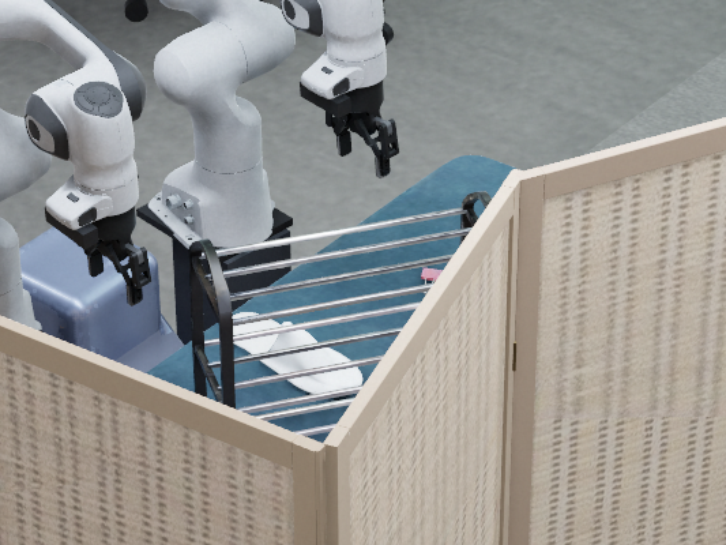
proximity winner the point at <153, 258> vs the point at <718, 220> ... The point at <718, 220>.
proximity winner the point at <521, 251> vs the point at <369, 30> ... The point at <521, 251>.
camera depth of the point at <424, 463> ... 3.12 m.
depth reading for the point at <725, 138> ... 3.31 m.
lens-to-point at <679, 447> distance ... 3.55 m.
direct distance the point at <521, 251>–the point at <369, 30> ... 1.12 m.
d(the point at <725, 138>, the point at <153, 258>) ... 1.64 m.
